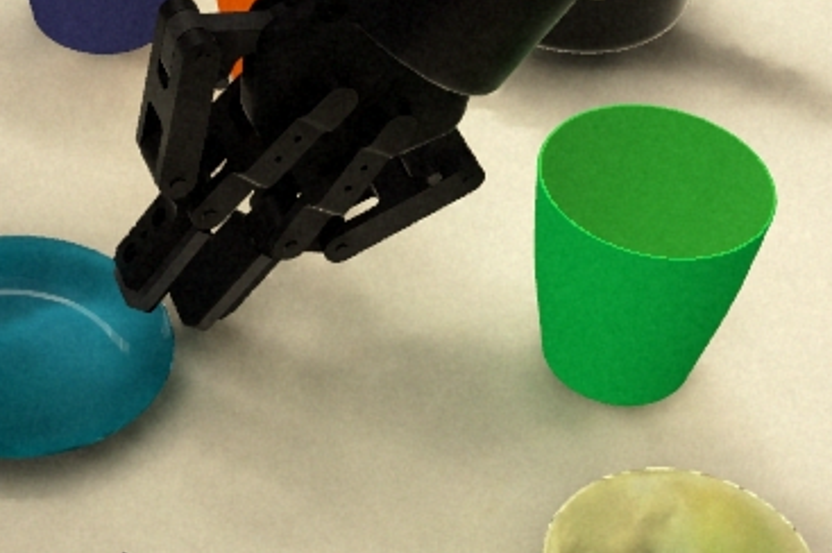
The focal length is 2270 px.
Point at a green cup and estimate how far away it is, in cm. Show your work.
Location: (640, 291)
Edges: (656, 107), (656, 401)
Size in pixels = 401 - 107 = 294 px
True size ≈ 9.8 cm
Distance = focal length × true size / size in pixels = 2270 × 9.8 / 294 = 75.7 cm
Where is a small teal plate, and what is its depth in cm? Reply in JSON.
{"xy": [23, 361], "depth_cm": 73.2}
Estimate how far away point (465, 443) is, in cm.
73.8
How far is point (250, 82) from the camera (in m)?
0.696
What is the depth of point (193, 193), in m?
0.708
